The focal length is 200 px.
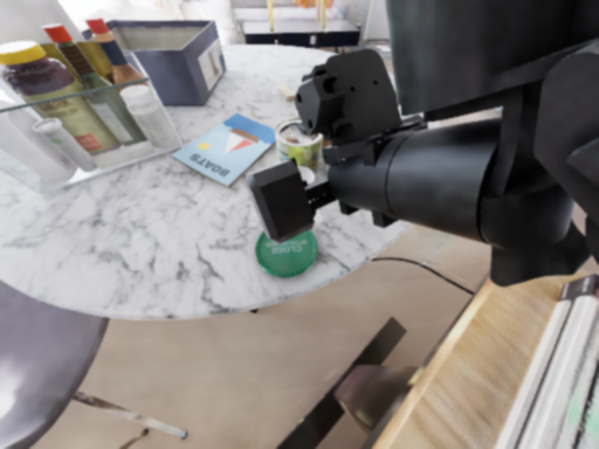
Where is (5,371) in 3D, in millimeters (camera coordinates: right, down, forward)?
(-676, 337, 460)

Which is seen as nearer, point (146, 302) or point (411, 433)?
point (411, 433)

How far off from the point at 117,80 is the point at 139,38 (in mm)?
440

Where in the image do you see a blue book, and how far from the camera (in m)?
[204, 153], 0.386 m

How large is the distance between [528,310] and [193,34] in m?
0.989

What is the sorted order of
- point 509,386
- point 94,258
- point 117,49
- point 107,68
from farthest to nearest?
point 107,68 > point 117,49 > point 94,258 > point 509,386

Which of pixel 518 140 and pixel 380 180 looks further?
pixel 380 180

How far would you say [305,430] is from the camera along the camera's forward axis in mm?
630

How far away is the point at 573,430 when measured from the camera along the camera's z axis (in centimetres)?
17.8

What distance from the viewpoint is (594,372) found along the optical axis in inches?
7.81

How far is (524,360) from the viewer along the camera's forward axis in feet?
0.768

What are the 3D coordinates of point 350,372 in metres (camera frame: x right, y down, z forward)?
(0.182, 0.530, 0.717)

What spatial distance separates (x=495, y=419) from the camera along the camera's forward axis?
0.206 meters

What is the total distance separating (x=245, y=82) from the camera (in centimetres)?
61.3

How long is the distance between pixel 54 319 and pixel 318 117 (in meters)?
0.805

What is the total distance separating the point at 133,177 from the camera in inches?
14.61

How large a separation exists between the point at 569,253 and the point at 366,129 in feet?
0.367

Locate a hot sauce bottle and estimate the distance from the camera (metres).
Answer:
(124, 68), 0.349 metres

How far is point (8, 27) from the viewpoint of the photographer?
0.995ft
